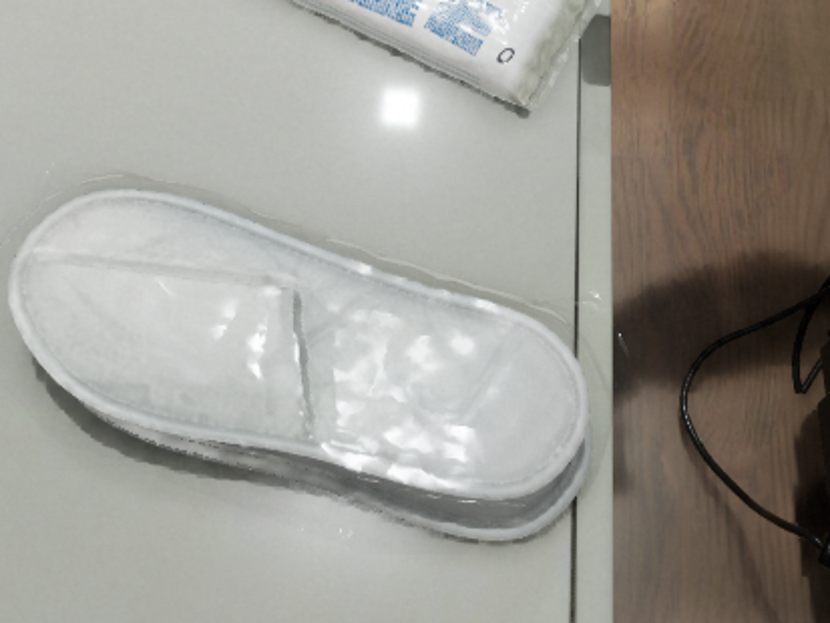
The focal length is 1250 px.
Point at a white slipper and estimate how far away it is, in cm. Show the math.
Position in the image: (382, 406)
Edge pixels: (232, 506), (304, 227)
Size in the image = sqrt((304 - 232)^2 + (506 - 227)^2) = 288 px
Physical size ≈ 13.1 cm
Distance from the camera = focal length * physical size / size in the image = 1250 * 13.1 / 288 = 56.9 cm
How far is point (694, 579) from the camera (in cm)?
115.1
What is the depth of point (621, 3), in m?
1.441
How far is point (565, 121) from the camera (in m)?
0.664
